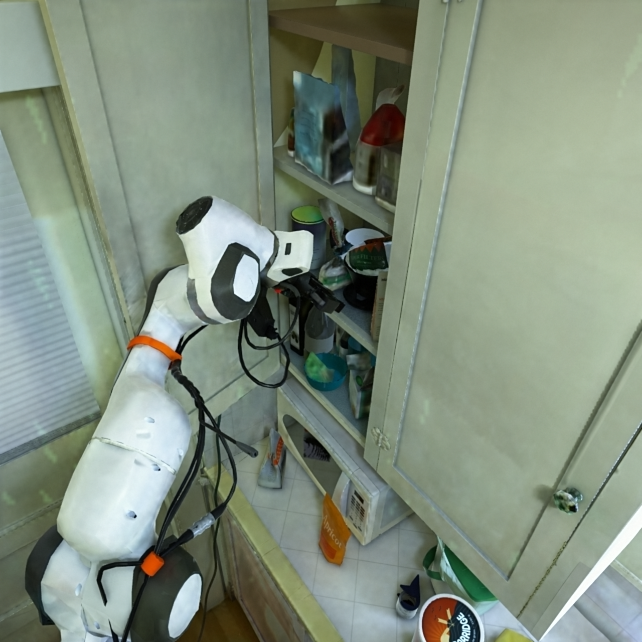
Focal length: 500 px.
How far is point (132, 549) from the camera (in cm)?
55.6
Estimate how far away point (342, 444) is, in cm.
133.5
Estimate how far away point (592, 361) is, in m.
0.627
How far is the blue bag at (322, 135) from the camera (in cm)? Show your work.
Physical size ≈ 18.2 cm
Edges: (321, 78), (324, 181)
Size in the image = √((324 − 321)² + (181 − 78)²) = 103 px
Distance from the camera = focal length × physical size ÷ size in the image = 500 × 18.2 ÷ 103 = 88.3 cm
